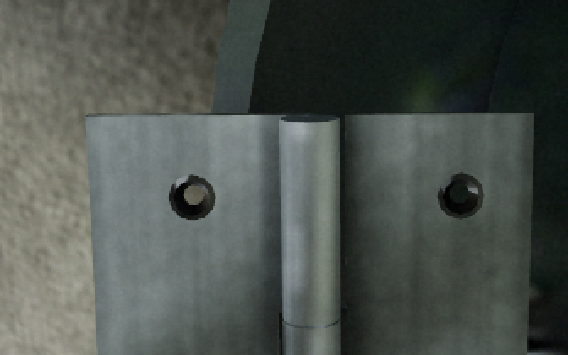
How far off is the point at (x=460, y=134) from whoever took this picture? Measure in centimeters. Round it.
approximately 13 centimeters

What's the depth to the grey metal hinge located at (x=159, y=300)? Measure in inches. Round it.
approximately 5 inches

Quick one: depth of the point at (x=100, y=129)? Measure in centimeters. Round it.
approximately 13 centimeters

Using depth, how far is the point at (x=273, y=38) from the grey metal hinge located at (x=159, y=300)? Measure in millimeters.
approximately 65 millimeters

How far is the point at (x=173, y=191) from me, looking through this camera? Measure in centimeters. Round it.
approximately 13 centimeters

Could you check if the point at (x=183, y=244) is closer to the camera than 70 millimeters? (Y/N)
N

